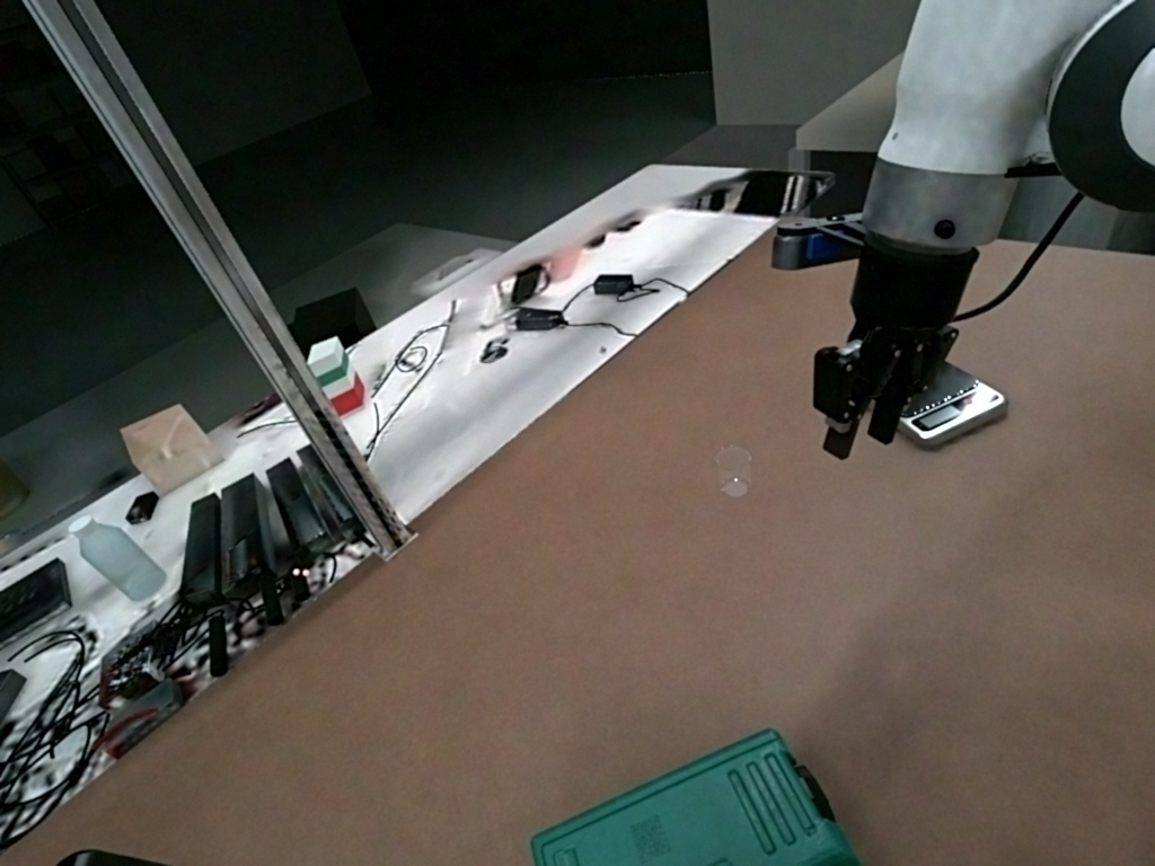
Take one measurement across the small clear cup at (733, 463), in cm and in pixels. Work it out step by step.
Real size ≈ 7.5 cm
Edge pixels: (733, 445), (733, 499)
Apparent size = 499 - 445 = 54 px
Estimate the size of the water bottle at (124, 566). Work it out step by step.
Real size ≈ 16.1 cm
Edge pixels: (77, 519), (152, 594)
Apparent size = sqrt((152 - 77)^2 + (594 - 519)^2) = 106 px
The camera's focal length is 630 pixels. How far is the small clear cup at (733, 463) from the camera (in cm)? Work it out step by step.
Distance = focal length * real size / apparent size = 630 * 7.5 / 54 = 87.5 cm
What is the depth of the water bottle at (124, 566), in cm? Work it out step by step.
Distance = focal length * real size / apparent size = 630 * 16.1 / 106 = 95.7 cm
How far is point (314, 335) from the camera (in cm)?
191.7
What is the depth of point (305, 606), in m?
0.924
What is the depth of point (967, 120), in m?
0.377
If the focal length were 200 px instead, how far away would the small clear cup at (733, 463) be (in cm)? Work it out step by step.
Distance = focal length * real size / apparent size = 200 * 7.5 / 54 = 27.8 cm
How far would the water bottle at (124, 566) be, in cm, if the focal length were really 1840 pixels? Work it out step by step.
Distance = focal length * real size / apparent size = 1840 * 16.1 / 106 = 279.5 cm
